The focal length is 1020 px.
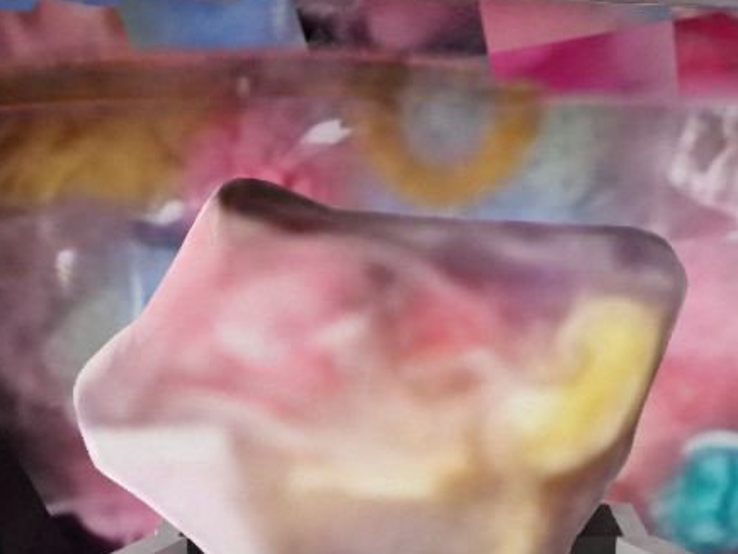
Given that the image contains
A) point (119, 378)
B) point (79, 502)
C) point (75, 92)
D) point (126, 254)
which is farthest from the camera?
point (79, 502)

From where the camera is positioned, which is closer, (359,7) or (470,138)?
(359,7)

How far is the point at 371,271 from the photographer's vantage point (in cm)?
16.1

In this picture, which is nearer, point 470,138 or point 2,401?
point 470,138

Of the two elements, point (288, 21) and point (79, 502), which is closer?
point (288, 21)

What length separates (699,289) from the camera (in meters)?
0.315

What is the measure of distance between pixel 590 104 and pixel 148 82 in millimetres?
124

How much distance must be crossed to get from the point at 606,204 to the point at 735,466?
108 millimetres

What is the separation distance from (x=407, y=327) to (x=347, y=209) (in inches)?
0.87

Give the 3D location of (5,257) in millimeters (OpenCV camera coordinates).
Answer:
(-119, -6, 339)

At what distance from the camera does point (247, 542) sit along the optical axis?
0.171m

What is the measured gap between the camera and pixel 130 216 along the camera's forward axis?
31.9 cm

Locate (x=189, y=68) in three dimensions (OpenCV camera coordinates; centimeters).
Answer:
(-5.0, -5.8, 28.8)

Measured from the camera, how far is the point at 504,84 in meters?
0.282

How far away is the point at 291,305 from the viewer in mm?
160

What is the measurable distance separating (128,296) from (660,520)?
0.205m

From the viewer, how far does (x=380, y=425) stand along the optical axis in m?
0.163

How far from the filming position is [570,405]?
169 millimetres

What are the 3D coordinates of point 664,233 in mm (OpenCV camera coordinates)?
(88, -13, 305)

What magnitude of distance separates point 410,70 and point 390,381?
5.52 inches

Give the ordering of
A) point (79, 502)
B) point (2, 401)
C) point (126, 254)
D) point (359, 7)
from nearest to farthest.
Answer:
point (359, 7)
point (126, 254)
point (2, 401)
point (79, 502)

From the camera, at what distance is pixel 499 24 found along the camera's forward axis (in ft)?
0.891

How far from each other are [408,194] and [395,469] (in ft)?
0.520
